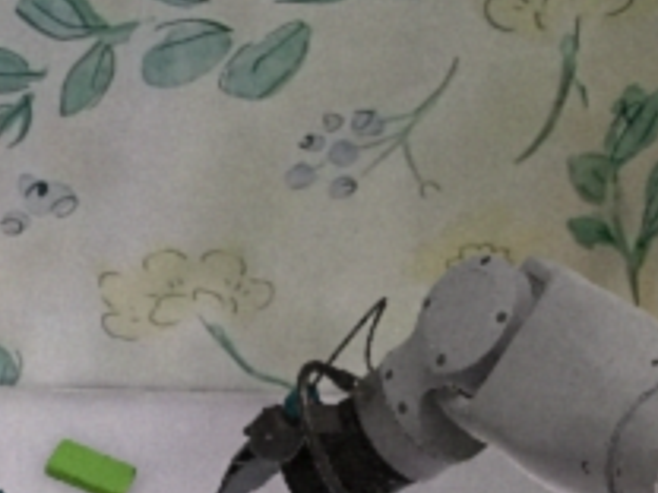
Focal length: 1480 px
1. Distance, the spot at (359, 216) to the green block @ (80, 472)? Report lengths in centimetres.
27.8 cm
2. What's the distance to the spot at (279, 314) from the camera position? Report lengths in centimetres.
111.7 cm
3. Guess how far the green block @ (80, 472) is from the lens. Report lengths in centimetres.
108.5 cm
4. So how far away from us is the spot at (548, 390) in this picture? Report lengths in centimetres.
73.9 cm
